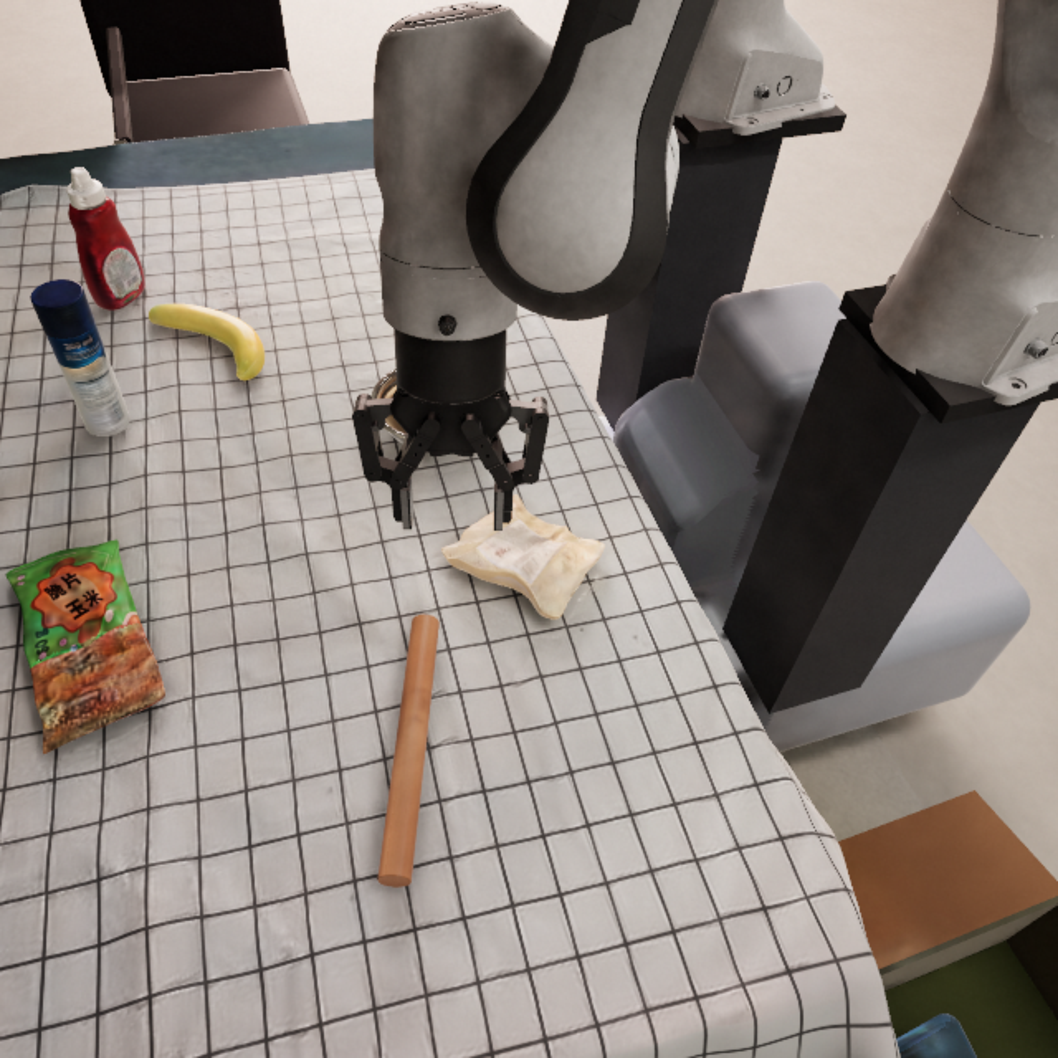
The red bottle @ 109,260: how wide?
About 67 millimeters across.
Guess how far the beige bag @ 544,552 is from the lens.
About 883 millimeters from the camera.
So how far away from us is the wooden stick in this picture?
I'd say 748 millimeters.
